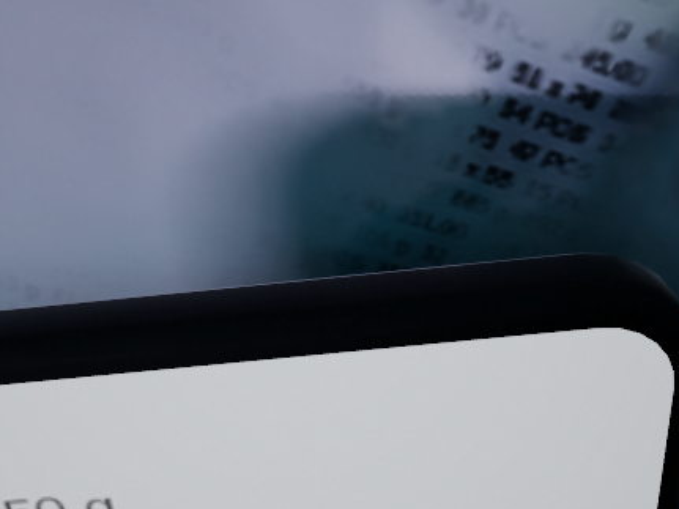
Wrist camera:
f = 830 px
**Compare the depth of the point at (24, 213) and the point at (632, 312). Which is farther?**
point at (24, 213)

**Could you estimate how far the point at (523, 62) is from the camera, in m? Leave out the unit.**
0.089

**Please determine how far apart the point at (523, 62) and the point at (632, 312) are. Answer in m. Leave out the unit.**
0.031

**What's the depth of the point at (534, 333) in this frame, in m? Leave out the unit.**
0.071

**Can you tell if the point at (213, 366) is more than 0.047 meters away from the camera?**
Yes.

